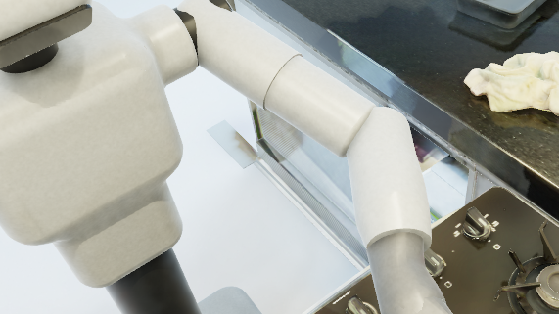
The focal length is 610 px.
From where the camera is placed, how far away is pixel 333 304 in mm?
959

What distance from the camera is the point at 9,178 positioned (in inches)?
27.72

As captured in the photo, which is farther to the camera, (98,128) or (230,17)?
(230,17)

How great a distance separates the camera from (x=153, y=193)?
868mm

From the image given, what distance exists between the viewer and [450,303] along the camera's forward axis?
93.1 cm

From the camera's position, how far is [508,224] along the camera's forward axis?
1.019 metres

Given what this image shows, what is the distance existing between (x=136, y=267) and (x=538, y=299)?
2.024ft

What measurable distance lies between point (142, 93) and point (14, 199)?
0.638 feet

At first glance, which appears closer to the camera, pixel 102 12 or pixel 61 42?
pixel 61 42

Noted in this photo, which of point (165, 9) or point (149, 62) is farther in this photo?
point (165, 9)

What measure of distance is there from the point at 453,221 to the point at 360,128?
37.5 cm

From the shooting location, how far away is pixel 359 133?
0.755 metres

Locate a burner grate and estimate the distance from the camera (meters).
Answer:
(547, 258), 0.933 meters

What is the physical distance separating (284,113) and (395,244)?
0.238m

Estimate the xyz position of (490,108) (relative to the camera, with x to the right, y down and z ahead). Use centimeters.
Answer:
(40.6, -9.4, 115.6)

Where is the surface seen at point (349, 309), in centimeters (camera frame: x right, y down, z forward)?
(10.8, 23.6, 93.2)

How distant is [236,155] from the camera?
96.20 inches

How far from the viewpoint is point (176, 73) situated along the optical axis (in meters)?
0.811
